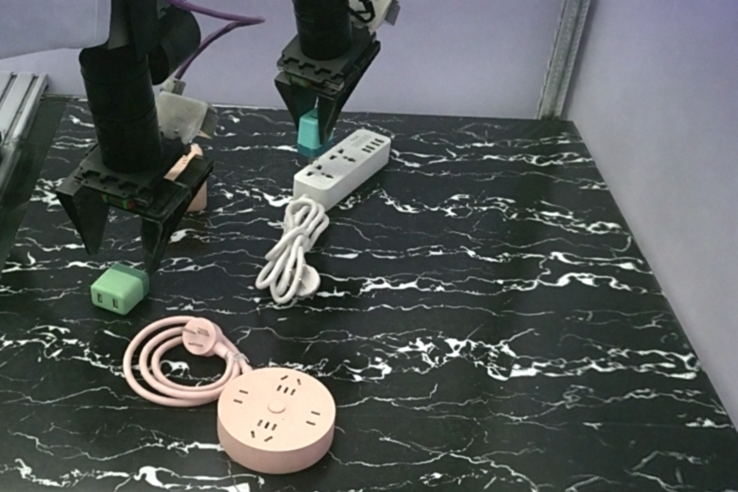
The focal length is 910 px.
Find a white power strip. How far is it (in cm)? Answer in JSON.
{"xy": [319, 177], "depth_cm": 106.7}
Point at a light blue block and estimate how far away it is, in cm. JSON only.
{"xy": [309, 134], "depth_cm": 102.6}
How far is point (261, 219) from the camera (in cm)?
104.9
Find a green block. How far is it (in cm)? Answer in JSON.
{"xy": [121, 299], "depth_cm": 88.9}
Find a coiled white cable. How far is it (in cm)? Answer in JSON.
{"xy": [309, 277], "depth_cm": 92.3}
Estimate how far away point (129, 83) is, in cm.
76.3
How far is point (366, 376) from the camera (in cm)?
85.6
